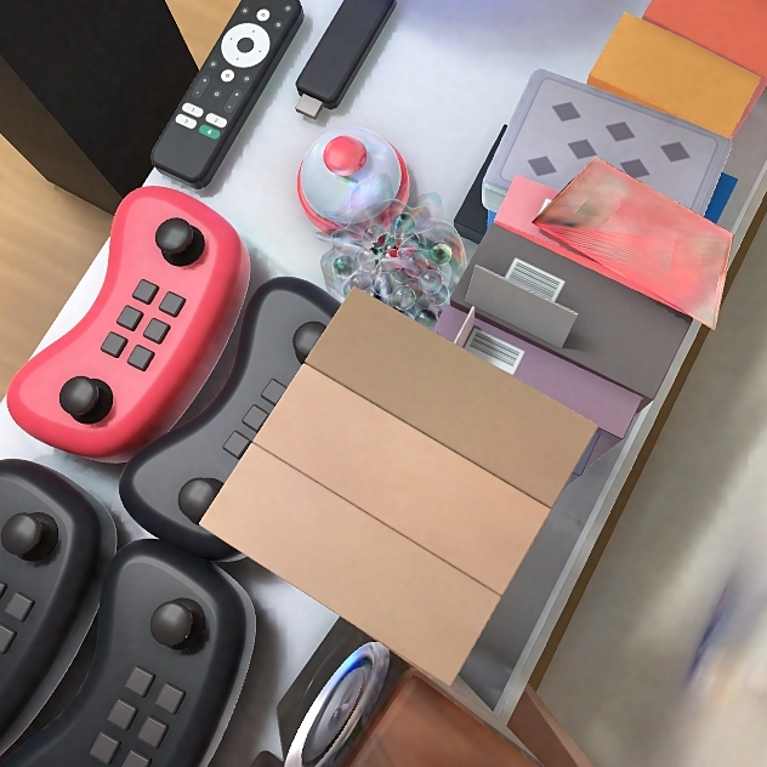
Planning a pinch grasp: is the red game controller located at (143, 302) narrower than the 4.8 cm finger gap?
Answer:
Nope
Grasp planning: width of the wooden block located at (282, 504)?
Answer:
2.5 cm
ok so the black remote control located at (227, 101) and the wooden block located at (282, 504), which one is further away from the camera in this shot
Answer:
The black remote control
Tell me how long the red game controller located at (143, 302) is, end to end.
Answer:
14.7 cm
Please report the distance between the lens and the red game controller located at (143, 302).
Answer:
44.1 cm
